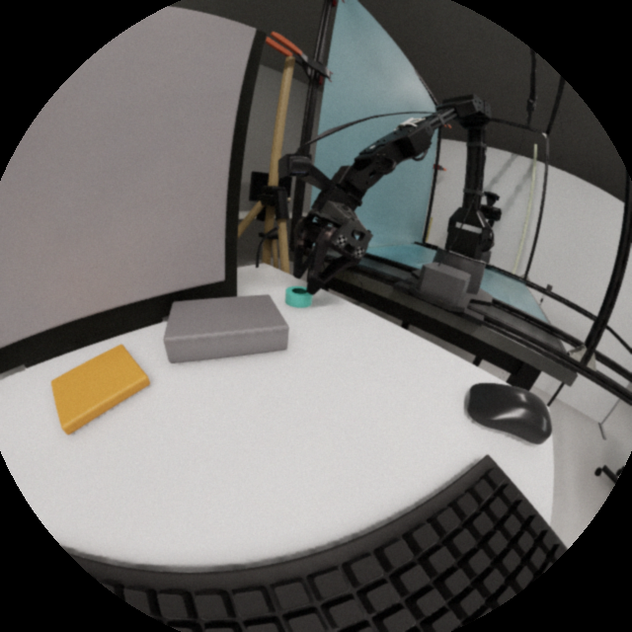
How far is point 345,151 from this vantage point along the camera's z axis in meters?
0.595

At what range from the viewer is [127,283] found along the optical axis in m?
0.199

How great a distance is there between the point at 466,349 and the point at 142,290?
578 mm

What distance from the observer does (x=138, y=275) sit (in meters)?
0.206

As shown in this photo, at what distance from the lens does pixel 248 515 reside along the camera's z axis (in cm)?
10.1

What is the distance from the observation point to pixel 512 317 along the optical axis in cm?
42.9

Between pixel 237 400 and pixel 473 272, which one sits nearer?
pixel 237 400

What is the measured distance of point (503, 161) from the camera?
40.97 inches

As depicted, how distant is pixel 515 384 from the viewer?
0.359 meters

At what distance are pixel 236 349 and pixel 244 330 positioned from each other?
2.2 centimetres

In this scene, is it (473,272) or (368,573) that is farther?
(473,272)

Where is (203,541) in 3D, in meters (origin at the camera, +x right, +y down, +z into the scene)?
(-0.063, 0.126, 0.078)

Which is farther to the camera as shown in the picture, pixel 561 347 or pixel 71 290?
pixel 561 347

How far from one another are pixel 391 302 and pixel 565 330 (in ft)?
5.578

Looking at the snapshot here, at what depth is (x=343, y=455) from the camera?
150 millimetres

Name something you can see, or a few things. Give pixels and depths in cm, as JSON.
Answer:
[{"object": "tripod", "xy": [272, 196], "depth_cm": 49.1}, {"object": "tape roll", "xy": [302, 298], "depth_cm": 34.9}, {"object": "grey box", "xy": [256, 328], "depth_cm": 23.0}, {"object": "orange block", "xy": [117, 372], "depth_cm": 16.1}]

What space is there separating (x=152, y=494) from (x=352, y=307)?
356 millimetres

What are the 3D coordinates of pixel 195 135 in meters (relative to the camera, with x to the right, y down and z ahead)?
(-0.132, -0.196, 0.181)
